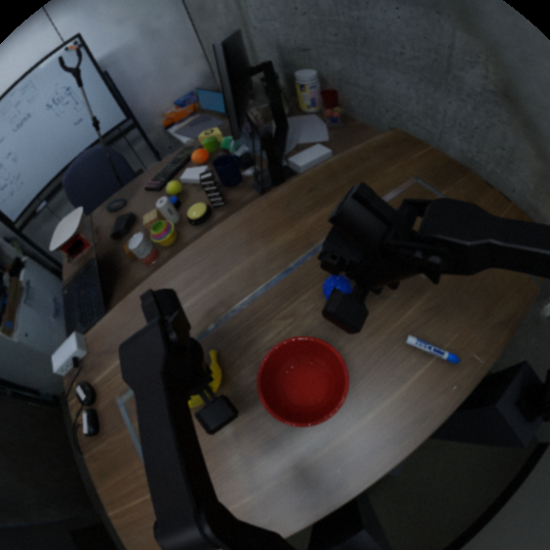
Prompt: I need the actual distance from the red bowl at x=294, y=387 to the black monitor at x=235, y=73, not the on-screen one. Use cm.
Response: around 94.9 cm

Prompt: I'd like to know the width of the red bowl at x=294, y=387. Use cm.
Response: around 16.3 cm

Prompt: Please tell me the depth of the black monitor at x=235, y=73 as seen from the camera. Use cm.
Response: around 61.5 cm

